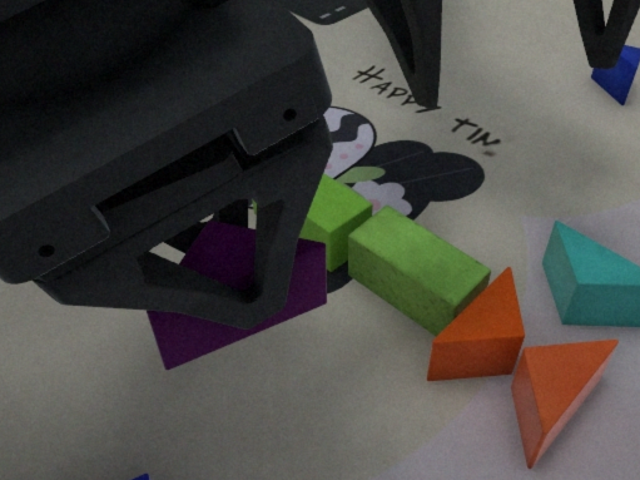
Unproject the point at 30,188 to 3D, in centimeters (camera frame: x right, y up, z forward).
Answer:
(-4.4, 0.8, 9.8)

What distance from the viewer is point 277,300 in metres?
0.190

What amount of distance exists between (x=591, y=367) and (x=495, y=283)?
50 mm

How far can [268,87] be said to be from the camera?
101 millimetres

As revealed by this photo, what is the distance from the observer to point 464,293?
0.843 feet

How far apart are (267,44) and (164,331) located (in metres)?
0.103

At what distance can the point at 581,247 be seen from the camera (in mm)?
271

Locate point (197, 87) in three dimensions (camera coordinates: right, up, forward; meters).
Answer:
(-0.020, 0.025, 0.103)

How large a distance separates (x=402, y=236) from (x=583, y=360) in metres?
0.091

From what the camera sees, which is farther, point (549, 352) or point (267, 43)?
point (549, 352)

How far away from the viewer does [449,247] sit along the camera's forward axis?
276 mm

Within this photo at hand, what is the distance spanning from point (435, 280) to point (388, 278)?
23 mm

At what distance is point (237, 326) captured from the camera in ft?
0.620

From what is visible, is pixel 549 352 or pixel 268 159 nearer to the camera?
pixel 268 159

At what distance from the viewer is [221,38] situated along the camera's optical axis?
0.363ft

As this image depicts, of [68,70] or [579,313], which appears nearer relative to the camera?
[68,70]

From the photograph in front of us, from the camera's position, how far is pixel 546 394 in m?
0.223
